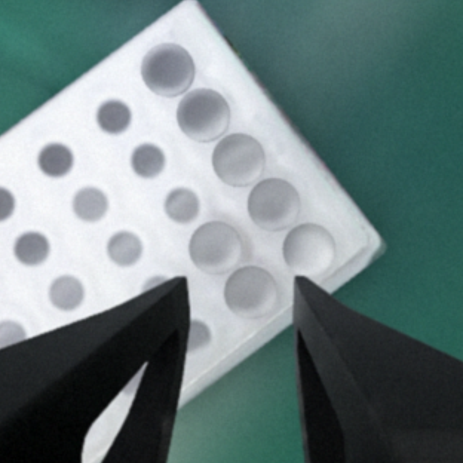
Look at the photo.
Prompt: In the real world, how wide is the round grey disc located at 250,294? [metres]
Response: about 0.020 m

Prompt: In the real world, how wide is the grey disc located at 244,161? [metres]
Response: about 0.020 m

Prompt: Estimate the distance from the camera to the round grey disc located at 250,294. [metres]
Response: about 0.160 m

